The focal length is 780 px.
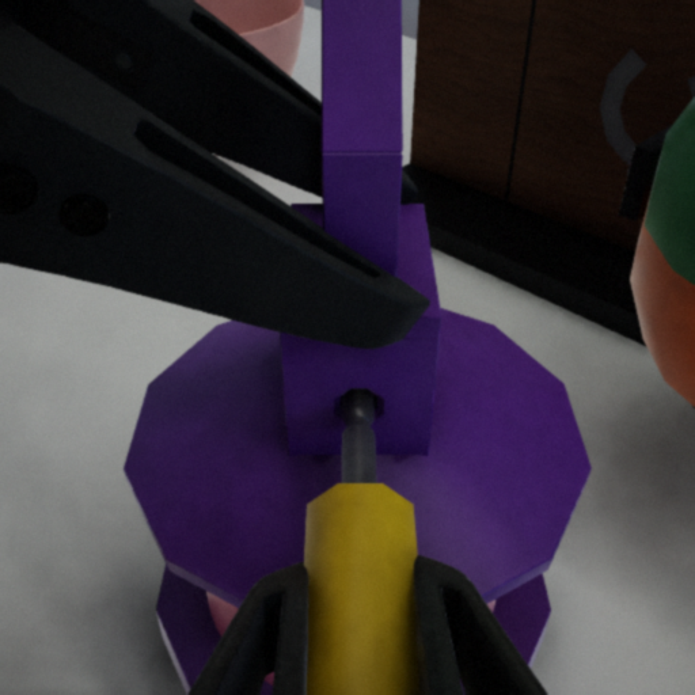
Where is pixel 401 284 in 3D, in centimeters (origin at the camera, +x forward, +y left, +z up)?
(12.8, -0.9, 1.0)

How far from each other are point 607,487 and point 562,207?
158 millimetres

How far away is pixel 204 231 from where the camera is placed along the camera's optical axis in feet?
0.363

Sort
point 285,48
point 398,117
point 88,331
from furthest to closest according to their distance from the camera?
point 285,48
point 88,331
point 398,117

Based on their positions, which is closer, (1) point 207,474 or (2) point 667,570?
(1) point 207,474

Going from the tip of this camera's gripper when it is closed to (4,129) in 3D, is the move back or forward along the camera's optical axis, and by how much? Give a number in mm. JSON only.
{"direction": "back", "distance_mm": 20}

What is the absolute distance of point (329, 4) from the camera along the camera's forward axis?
0.385 ft

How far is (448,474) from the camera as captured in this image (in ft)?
0.507

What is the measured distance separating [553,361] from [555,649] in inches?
4.95

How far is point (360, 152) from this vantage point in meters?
0.115

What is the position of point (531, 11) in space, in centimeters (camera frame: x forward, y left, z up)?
(33.5, -7.8, 14.3)

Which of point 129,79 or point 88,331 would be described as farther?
point 88,331

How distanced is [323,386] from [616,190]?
0.246m

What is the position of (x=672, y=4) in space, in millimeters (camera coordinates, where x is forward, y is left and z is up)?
(293, -122, 128)

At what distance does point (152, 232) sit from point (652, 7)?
0.263 meters

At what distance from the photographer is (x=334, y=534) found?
115mm

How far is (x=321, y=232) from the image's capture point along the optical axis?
0.122 metres

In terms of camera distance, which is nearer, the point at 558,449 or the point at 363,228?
the point at 363,228

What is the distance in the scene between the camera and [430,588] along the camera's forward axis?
10.7cm

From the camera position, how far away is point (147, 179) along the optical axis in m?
0.104

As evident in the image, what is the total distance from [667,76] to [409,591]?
267mm

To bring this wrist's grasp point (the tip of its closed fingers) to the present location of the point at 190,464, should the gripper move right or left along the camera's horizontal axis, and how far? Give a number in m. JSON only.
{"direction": "left", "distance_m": 0.034}

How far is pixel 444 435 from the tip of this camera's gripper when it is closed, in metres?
0.050

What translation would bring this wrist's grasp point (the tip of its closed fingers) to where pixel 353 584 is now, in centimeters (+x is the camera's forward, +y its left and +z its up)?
(-0.8, 0.1, 0.4)

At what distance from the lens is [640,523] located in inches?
9.60

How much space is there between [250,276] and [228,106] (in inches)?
1.95

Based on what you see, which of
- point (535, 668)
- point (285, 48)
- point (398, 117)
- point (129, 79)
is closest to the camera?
point (398, 117)
